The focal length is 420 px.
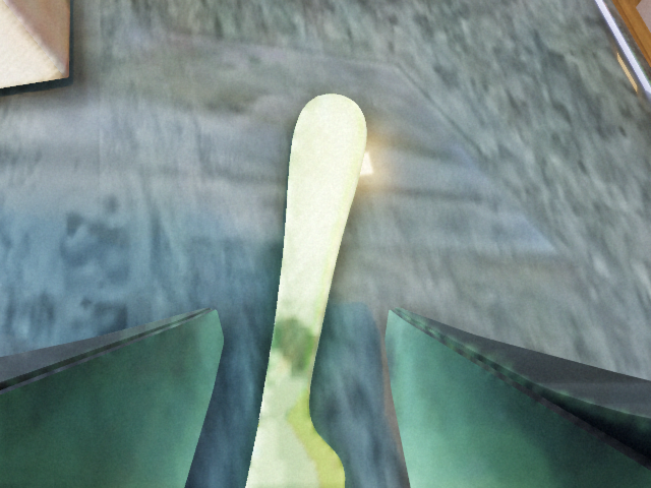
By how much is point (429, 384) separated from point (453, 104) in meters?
0.105

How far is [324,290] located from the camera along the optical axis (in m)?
0.109

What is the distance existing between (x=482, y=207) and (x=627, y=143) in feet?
0.179

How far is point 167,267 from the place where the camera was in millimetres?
117

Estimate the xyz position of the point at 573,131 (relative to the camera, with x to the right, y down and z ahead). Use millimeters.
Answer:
(80, -36, 135)

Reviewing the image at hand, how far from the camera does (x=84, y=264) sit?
0.385ft

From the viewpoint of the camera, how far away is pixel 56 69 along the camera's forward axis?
0.424 feet

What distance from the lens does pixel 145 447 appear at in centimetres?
6.1

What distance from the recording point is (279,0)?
0.154 meters

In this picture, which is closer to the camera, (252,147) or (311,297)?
(311,297)

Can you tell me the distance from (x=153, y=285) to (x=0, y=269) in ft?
0.141

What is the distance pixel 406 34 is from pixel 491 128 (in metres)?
0.047

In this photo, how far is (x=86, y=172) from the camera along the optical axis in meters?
0.128

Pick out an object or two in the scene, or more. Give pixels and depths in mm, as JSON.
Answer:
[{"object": "pale yellow-green knife", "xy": [278, 445], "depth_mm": 99}]

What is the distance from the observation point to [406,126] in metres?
0.135

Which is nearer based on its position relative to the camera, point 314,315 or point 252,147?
point 314,315

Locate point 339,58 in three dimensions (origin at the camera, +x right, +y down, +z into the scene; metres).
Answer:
(0.005, -0.064, 0.144)
